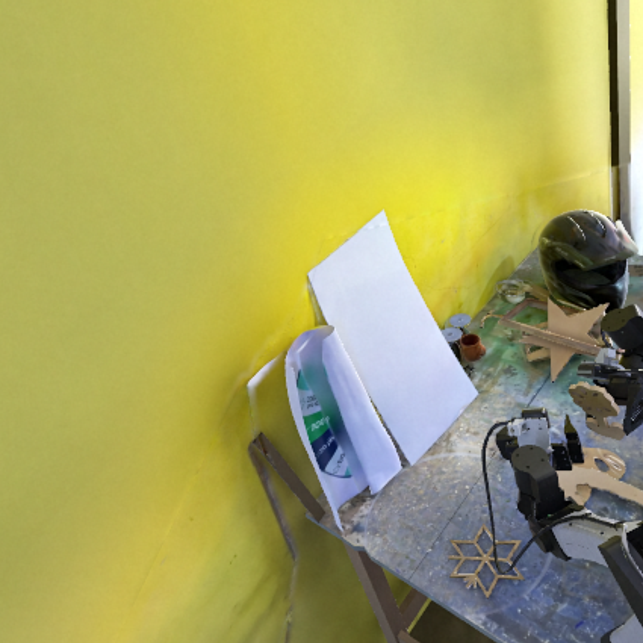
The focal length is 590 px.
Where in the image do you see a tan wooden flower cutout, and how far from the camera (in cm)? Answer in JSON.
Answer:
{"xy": [607, 407], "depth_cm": 106.9}

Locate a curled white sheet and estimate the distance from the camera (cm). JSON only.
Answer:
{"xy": [357, 434], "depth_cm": 137.0}

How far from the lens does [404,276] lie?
1.48m

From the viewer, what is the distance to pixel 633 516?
1.23 m

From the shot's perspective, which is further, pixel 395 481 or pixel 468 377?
pixel 468 377

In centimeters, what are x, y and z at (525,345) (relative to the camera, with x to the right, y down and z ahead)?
(54.8, 6.3, 163.4)

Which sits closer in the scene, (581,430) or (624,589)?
(624,589)

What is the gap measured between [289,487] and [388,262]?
0.58 metres

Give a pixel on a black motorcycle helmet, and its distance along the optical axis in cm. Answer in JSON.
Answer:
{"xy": [596, 232], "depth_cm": 164.4}

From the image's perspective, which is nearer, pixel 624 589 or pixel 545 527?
pixel 624 589

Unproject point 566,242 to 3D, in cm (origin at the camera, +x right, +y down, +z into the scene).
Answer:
(67.6, -21.9, 167.5)

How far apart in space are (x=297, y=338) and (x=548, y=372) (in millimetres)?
713

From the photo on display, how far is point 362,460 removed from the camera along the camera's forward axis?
1.39 m

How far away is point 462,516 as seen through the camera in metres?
1.33

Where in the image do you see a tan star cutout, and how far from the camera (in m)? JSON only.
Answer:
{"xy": [556, 323], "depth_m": 1.599}

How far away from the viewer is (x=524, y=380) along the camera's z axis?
159.4 cm

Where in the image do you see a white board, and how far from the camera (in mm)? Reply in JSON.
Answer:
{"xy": [419, 409], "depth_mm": 1497}

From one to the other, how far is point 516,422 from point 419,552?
41.7 centimetres

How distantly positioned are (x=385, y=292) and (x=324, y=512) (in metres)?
0.54

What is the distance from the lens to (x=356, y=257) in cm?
137.4

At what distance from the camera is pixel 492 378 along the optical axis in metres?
1.63

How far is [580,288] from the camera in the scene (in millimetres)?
1697
